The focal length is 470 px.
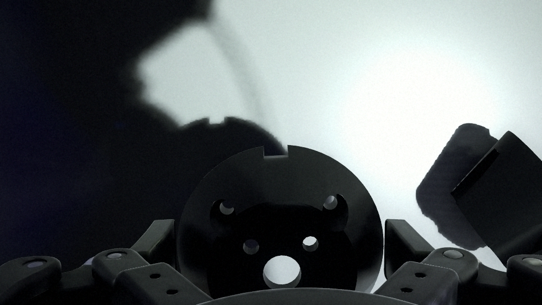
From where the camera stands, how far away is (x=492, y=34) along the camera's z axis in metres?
0.233

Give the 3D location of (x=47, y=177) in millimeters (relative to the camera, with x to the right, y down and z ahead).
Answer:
(-115, 13, 244)

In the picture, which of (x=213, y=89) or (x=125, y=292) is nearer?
(x=125, y=292)

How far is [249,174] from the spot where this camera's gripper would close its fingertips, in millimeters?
36

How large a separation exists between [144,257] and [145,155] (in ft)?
0.387

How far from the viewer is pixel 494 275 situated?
12.3cm

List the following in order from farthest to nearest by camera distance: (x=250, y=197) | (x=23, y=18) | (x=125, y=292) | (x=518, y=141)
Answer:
(x=23, y=18), (x=518, y=141), (x=250, y=197), (x=125, y=292)

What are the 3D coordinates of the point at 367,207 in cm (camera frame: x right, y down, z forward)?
(3.3, 1.9, 16.2)

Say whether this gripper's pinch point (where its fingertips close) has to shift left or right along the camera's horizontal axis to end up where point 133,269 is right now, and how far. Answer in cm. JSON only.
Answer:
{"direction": "left", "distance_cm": 3.3}

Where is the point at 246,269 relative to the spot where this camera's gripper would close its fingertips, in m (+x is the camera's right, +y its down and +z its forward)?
(-0.011, 0.004, -0.033)

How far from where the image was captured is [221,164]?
16.5 centimetres

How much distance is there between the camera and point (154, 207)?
246 millimetres

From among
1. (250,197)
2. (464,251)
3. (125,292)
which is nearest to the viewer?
(125,292)

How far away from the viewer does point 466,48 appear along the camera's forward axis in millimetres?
234

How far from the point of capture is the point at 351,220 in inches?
5.93

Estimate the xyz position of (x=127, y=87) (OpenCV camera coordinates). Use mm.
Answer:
(-72, -32, 238)

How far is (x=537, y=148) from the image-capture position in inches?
9.49

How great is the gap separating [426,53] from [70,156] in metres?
0.187

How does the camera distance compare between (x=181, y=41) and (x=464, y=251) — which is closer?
(x=464, y=251)

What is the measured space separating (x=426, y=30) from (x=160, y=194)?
0.157 meters

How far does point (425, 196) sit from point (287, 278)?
8.4 cm

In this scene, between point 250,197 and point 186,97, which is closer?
point 250,197

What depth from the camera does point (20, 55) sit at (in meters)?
0.236

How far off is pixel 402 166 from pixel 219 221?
12.0 cm

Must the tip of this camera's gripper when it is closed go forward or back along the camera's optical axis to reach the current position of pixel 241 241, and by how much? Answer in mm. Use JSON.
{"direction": "back", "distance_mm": 34}

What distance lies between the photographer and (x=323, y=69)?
236 millimetres

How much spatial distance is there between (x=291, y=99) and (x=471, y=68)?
0.091 metres
